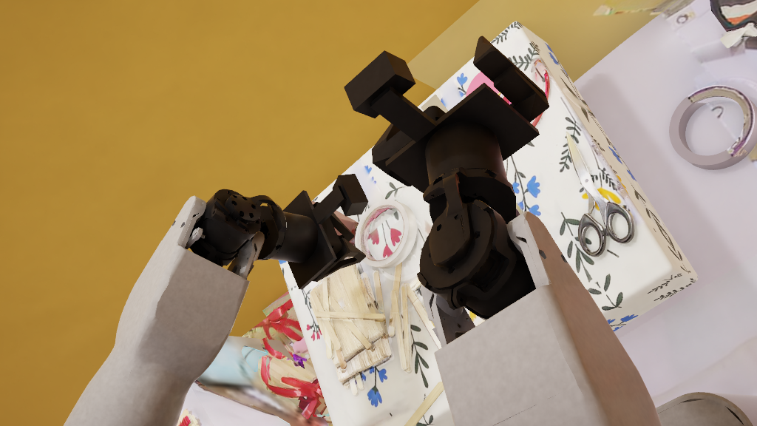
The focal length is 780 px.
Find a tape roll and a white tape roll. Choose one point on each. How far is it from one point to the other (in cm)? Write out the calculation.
Tape roll: at (747, 144), depth ≈ 99.5 cm
White tape roll: at (364, 223), depth ≈ 111.8 cm
Gap across the image ≈ 50.0 cm
Depth gap = 111.8 - 99.5 = 12.3 cm
Distance = √(gap across the image² + depth gap²) = √(50.0² + 12.3²) = 51.5 cm
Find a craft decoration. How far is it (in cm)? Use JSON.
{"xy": [284, 378], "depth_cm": 133.2}
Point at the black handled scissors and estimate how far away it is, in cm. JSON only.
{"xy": [588, 222], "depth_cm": 90.2}
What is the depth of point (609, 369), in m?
0.452
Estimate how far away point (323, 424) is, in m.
1.351
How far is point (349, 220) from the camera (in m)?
1.121
